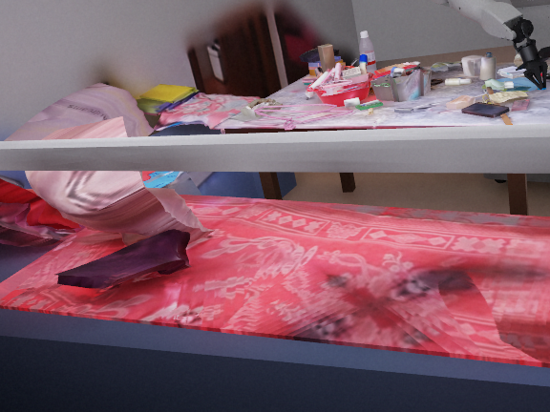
Operator: Say which is nearer to the lens: the surface at column 389, row 94 or the smartphone at column 491, row 113.
Robot: The smartphone at column 491, row 113.
Operator: depth from camera for the surface at column 315, row 86
Robot: 2.69 m.
Operator: The red basket at column 338, row 99 is it farther from camera than the surface at column 524, row 32?
Robot: Yes.
